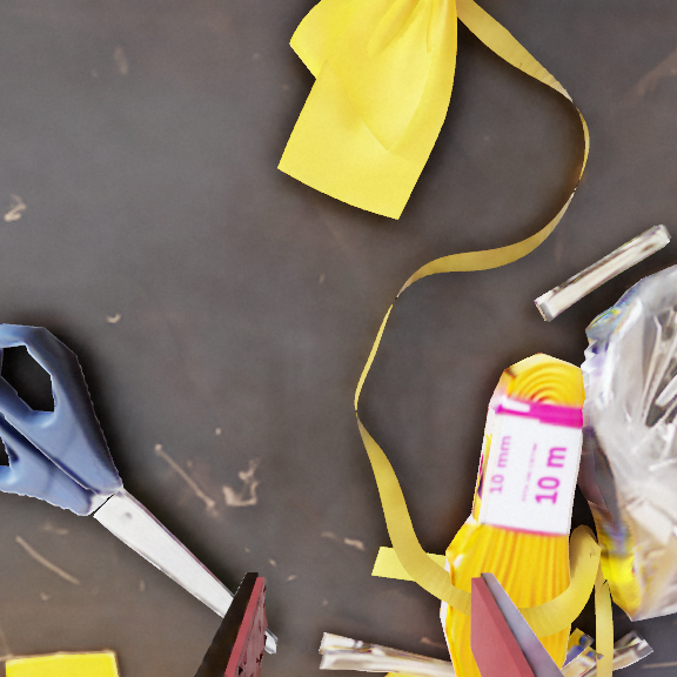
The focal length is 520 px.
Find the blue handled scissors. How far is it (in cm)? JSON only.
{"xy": [75, 468], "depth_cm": 16.4}
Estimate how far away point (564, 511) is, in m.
0.170
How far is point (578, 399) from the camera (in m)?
0.164
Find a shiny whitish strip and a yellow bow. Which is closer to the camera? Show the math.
Shiny whitish strip: pixel (567, 290), depth ≈ 16.3 cm
Yellow bow: pixel (383, 80), depth ≈ 14.0 cm
Depths: 14.0 < 16.3
Closer to the camera: yellow bow
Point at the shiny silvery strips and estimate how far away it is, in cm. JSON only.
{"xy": [376, 657], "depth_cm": 18.4}
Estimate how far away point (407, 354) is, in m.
0.169
